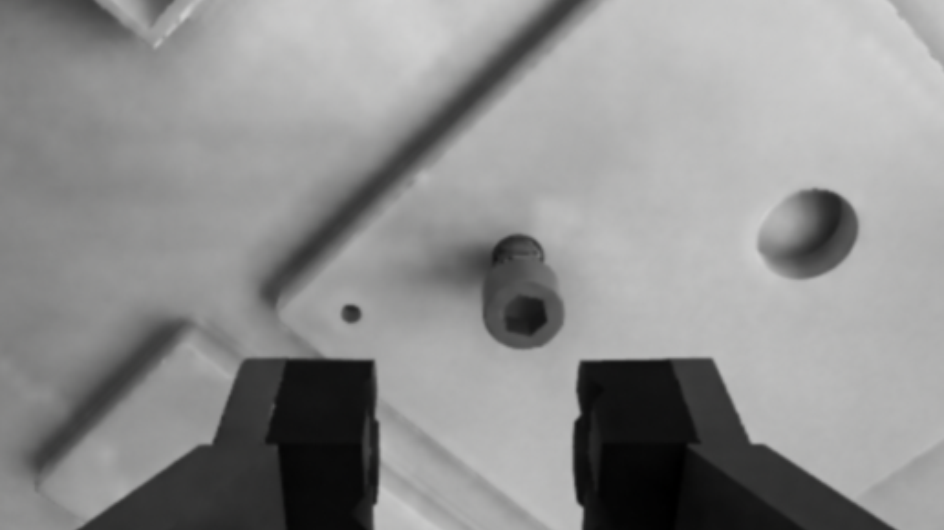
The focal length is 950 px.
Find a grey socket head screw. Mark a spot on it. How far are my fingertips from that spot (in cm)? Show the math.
Where the fingertips would meet: pixel (476, 400), depth ≈ 11.3 cm
Grey socket head screw: pixel (511, 284), depth ≈ 14.7 cm
Forward = object depth - fingertip depth = 14.7 - 11.3 = 3.4 cm
Right of the fingertips ≈ 0.6 cm
Down from the fingertips ≈ -1.2 cm
Total distance = √(forward² + right² + down²) = √(3.4² + 0.6² + (-1.2)²) = 3.7 cm
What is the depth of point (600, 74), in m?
0.151
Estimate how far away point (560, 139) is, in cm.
15.6
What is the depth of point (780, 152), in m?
0.157
